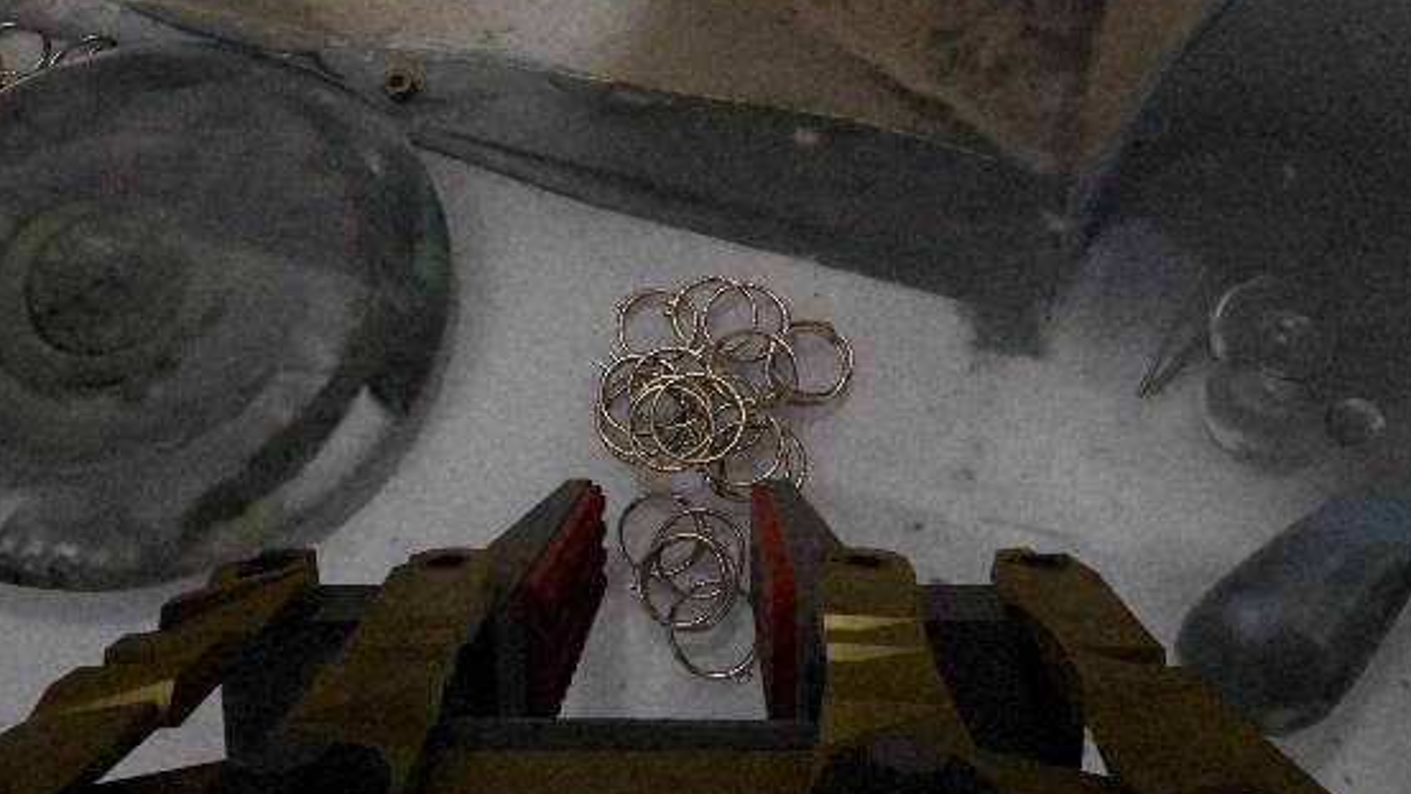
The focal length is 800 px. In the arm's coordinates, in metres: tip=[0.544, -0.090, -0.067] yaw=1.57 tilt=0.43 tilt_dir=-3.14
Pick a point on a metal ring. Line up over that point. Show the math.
Metal ring: pixel (738, 399)
Where the gripper would land: (681, 552)
Gap right in the picture ≈ 0.012 m
Gap up in the picture ≈ 0.028 m
Picture right, in the arm's axes = (cos(yaw), sin(yaw)) = (cos(1.57), sin(1.57)) = (0.001, 1.000)
Picture up, in the arm's axes = (-sin(yaw), cos(yaw)) = (-1.000, 0.001)
Move = gap right * picture right + gap up * picture up = 0.012 * (0.001, 1.000) + 0.028 * (-1.000, 0.001) = (-0.028, 0.012) m
Goal = tip + move = (0.544, -0.090) + (-0.028, 0.012) = (0.516, -0.078) m
Distance to move = sqrt((-0.028)^2 + 0.012^2) = 0.030 m
Already lined up (within 0.02 m)? 0.030 >= 0.02, so no
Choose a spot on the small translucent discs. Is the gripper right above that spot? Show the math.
Small translucent discs: pixel (1254, 404)
Where the gripper would land: (681, 552)
Gap right in the picture ≈ 0.122 m
Gap up in the picture ≈ 0.030 m
Picture right, in the arm's axes = (cos(yaw), sin(yaw)) = (cos(1.57), sin(1.57)) = (0.001, 1.000)
Picture up, in the arm's axes = (-sin(yaw), cos(yaw)) = (-1.000, 0.001)
Move = gap right * picture right + gap up * picture up = 0.122 * (0.001, 1.000) + 0.030 * (-1.000, 0.001) = (-0.030, 0.122) m
Goal = tip + move = (0.544, -0.090) + (-0.030, 0.122) = (0.514, 0.032) m
Distance to move = sqrt((-0.030)^2 + 0.122^2) = 0.126 m
Lined up (within 0.02 m)? 0.126 >= 0.02, so no
